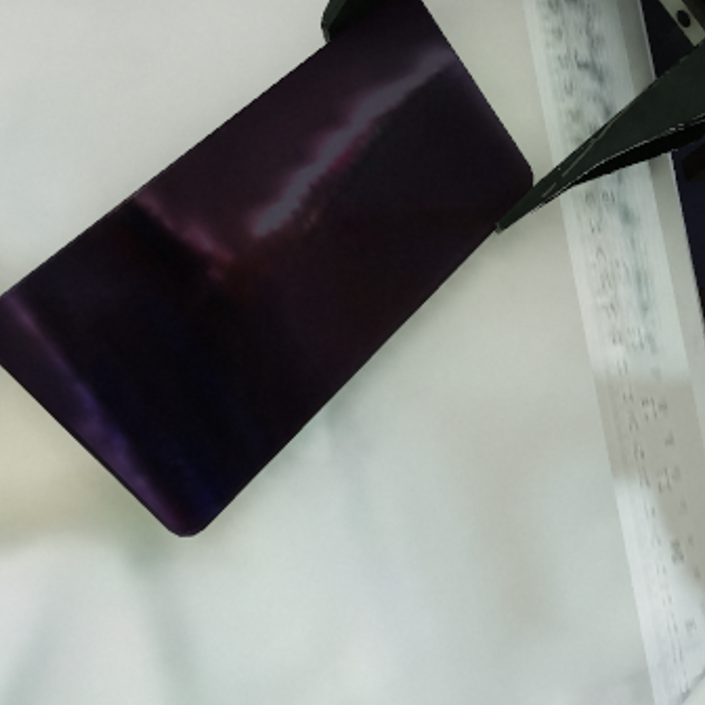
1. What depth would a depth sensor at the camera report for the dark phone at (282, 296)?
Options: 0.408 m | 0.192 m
0.192 m
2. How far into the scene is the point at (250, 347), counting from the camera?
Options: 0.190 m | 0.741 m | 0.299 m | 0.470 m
0.190 m
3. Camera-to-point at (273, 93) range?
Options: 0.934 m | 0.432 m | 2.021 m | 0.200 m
0.200 m
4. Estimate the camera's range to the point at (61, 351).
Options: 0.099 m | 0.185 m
0.185 m
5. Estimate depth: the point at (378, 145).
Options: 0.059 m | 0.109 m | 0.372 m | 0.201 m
0.201 m
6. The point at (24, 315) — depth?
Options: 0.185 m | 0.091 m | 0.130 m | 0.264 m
0.185 m
